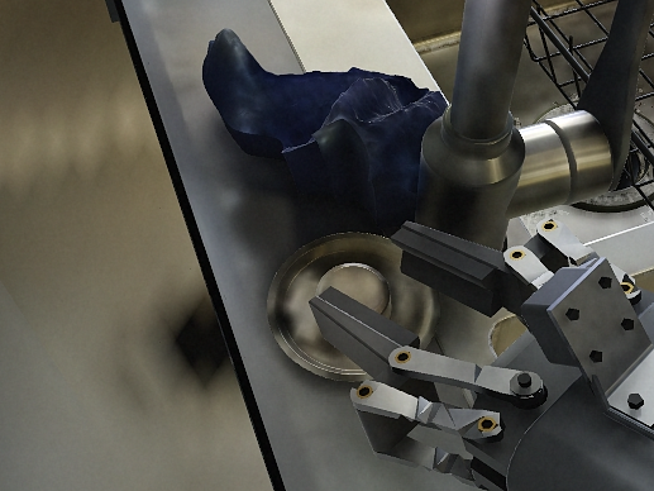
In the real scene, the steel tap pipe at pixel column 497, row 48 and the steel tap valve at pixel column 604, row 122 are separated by 9.6 centimeters, point to point.
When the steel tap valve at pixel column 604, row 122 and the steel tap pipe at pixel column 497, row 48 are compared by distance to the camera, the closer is the steel tap pipe.
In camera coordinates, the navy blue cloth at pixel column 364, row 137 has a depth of 37.4 centimeters.
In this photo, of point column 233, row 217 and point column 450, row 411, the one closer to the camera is point column 450, row 411.
